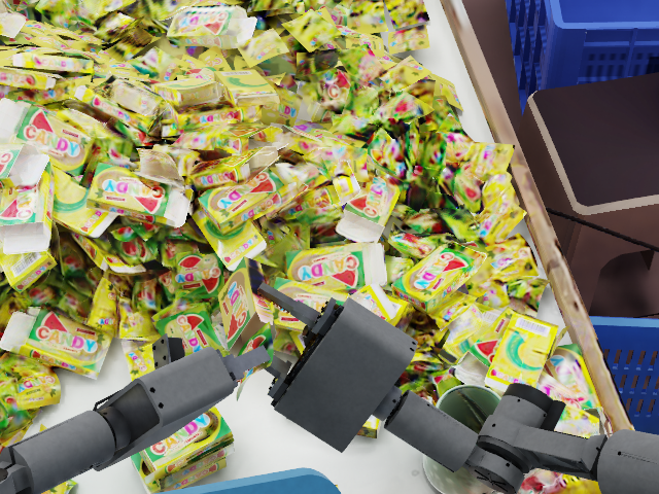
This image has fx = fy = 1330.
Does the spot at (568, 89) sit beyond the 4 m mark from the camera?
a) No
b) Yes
a

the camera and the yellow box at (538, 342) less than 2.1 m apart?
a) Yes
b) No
a

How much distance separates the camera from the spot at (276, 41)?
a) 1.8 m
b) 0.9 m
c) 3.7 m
a

